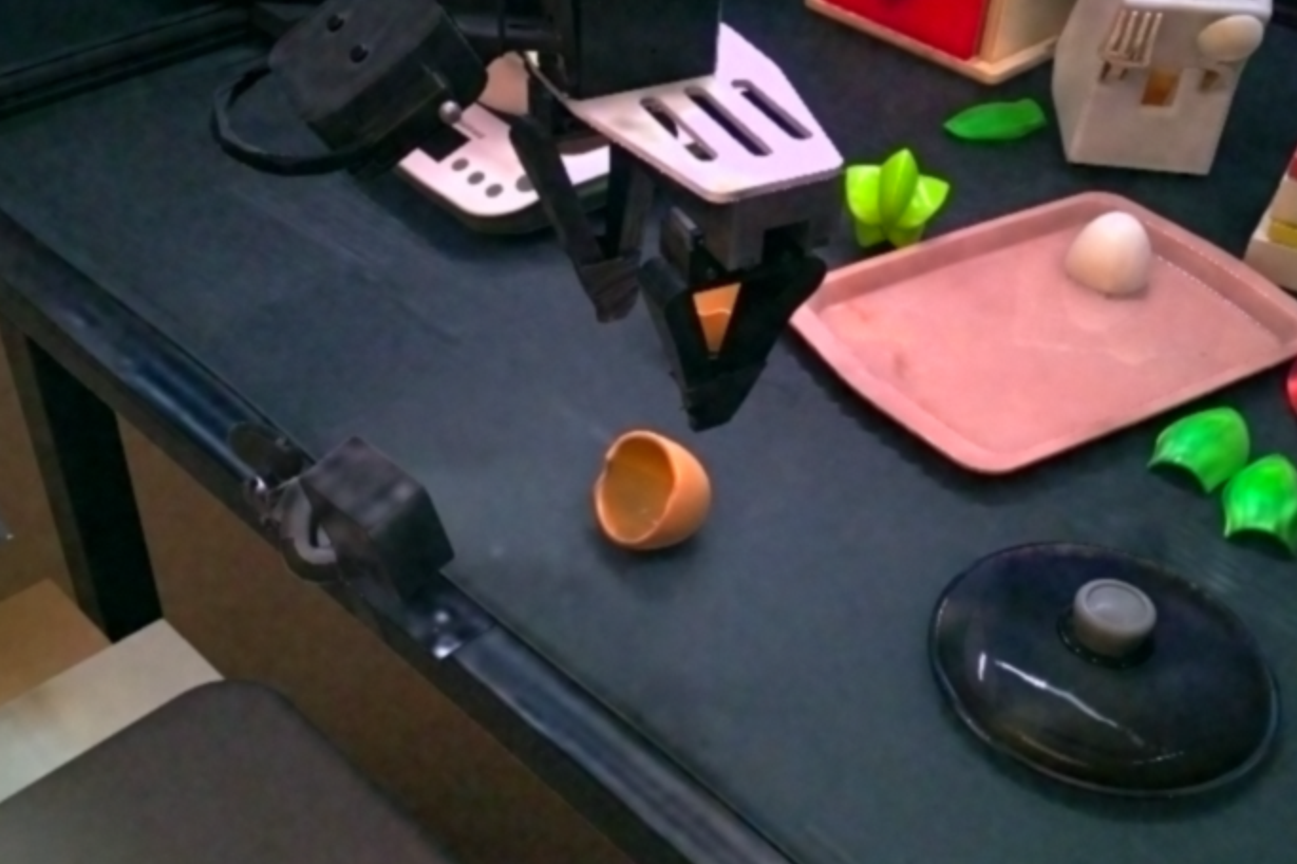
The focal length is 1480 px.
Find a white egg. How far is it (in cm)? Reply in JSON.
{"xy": [1119, 255], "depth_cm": 69.0}
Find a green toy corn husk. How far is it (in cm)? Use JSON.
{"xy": [1227, 445], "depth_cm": 60.5}
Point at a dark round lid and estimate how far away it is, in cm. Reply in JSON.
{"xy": [1100, 659], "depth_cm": 49.7}
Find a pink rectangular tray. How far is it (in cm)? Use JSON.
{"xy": [1009, 388], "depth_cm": 64.0}
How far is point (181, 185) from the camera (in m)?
0.749
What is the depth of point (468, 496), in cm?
57.8
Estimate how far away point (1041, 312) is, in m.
0.686
